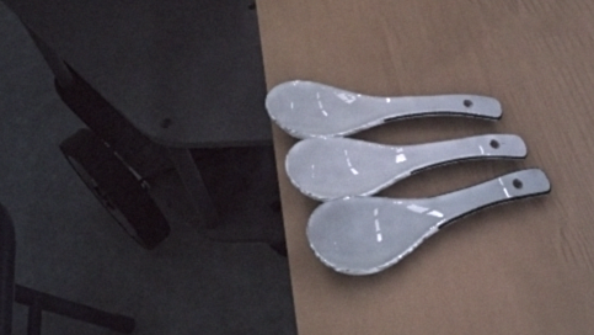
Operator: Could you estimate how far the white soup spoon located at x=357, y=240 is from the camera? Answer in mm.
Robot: 367
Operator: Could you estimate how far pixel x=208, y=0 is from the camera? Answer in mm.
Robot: 841
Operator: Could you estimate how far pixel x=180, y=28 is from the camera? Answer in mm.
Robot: 820
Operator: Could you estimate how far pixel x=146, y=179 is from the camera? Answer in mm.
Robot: 959
